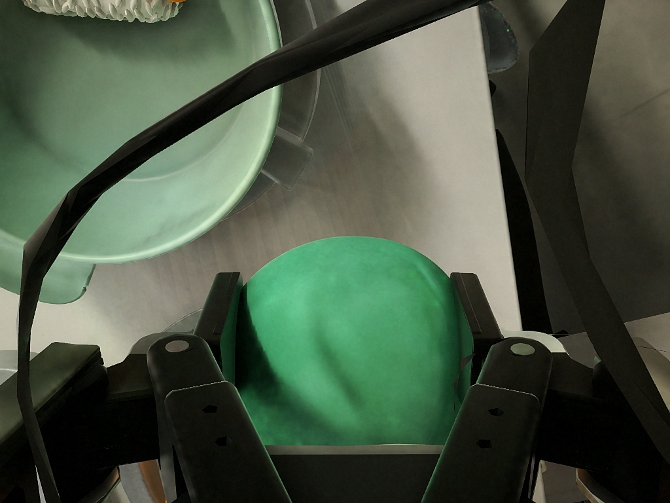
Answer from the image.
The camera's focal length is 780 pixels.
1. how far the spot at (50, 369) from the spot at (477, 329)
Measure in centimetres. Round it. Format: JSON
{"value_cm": 8}
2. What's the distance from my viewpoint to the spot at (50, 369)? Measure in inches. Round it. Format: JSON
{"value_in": 5}
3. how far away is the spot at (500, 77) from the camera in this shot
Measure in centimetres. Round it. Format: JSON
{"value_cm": 115}
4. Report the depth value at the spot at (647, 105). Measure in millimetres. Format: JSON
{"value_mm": 1151}
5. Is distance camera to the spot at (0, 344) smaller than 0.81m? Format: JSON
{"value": true}
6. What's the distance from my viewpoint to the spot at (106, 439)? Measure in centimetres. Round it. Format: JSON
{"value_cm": 14}
